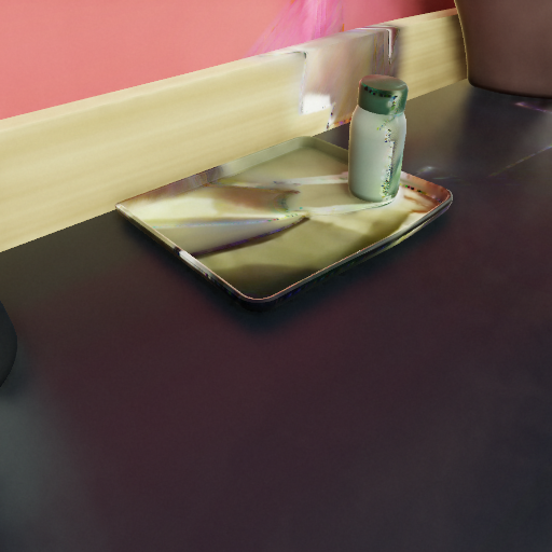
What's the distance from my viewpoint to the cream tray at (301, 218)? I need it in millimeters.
About 384 mm from the camera.
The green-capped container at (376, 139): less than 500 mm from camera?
Yes
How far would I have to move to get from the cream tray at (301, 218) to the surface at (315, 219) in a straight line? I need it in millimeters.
Around 10 mm, point to point.
